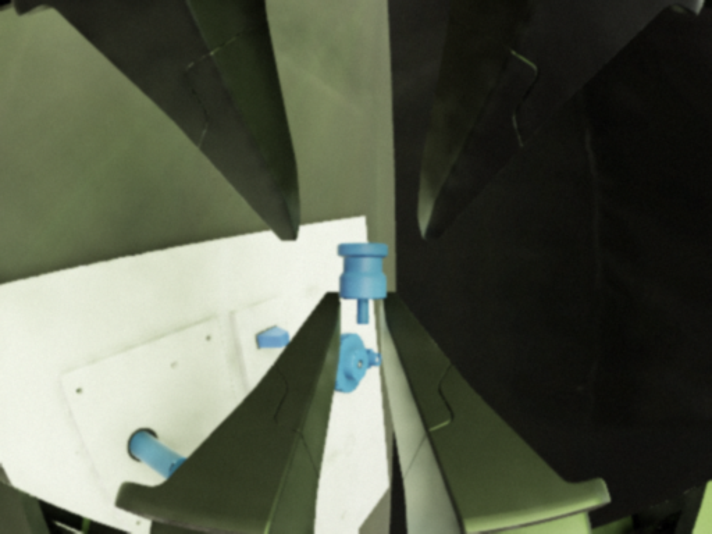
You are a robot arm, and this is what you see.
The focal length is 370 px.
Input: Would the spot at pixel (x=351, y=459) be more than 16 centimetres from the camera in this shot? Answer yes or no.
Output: yes
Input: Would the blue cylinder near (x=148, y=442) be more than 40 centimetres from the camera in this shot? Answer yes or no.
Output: no
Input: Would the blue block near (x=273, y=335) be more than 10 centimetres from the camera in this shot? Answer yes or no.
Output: yes
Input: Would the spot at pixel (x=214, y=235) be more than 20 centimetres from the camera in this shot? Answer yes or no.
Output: yes
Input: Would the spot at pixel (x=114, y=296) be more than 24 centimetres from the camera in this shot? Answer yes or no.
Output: no
